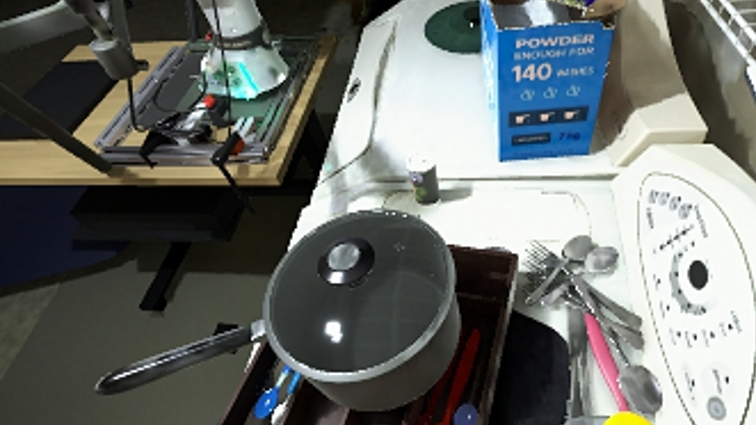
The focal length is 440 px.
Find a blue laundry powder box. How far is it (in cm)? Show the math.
Pixel: (544, 97)
Edge pixels: (482, 28), (616, 18)
Size in the image = sqrt((616 - 482)^2 + (28 - 18)^2) = 134 px
Real size ≈ 19.8 cm
Depth = focal length * real size / size in the image = 440 * 19.8 / 134 = 65.0 cm
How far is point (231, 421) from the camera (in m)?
0.510
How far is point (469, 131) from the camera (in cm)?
84.7
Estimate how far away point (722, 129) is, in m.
1.063
